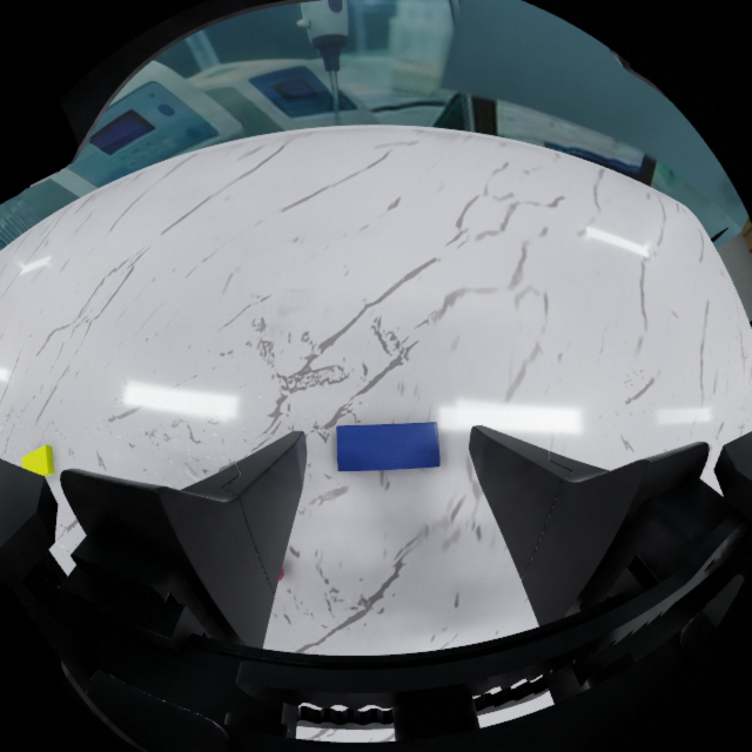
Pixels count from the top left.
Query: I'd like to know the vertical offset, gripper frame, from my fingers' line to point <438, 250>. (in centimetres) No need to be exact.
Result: According to the wrist camera, point <438, 250> sits relative to the claw's center line at 8 cm up.
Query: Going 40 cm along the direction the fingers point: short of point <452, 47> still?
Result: no
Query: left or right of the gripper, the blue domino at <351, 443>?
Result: To center on the blue domino at <351, 443>, the arm must translate left.
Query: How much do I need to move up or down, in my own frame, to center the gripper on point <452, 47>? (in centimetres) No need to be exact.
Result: The TCP, moving up or down in the tool frame to center on point <452, 47>, needs to go 38 cm up.
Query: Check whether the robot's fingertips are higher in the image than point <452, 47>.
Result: No.
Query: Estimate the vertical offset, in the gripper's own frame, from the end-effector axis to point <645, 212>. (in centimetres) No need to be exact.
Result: In the end effector's frame, point <645, 212>'s up/down displacement from the approach line is 16 cm up.
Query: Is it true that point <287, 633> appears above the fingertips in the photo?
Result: No.
